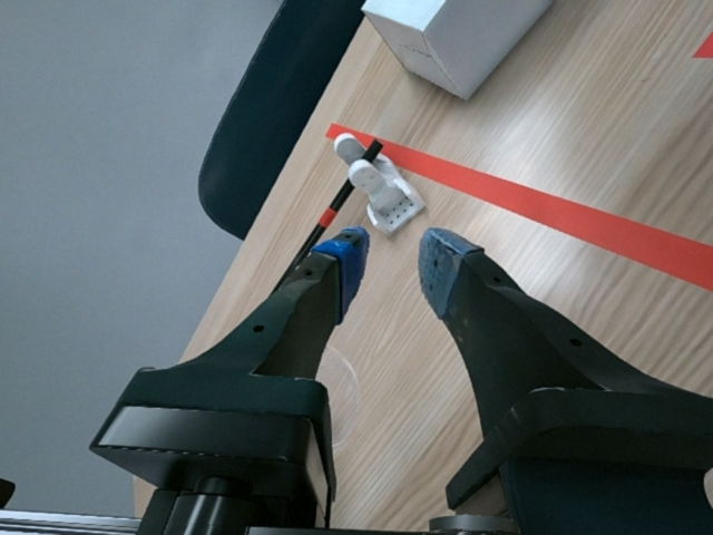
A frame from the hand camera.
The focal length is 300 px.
- the white rod holder at 383,207 forward offset from the gripper tips along the tool axis: 0.148m.
- axial distance tip to point 501,200: 0.105m.
- jaw tips to point 701,174 forward along the gripper's axis: 0.059m.
- point 554,20 separation from fingertips: 0.253m.
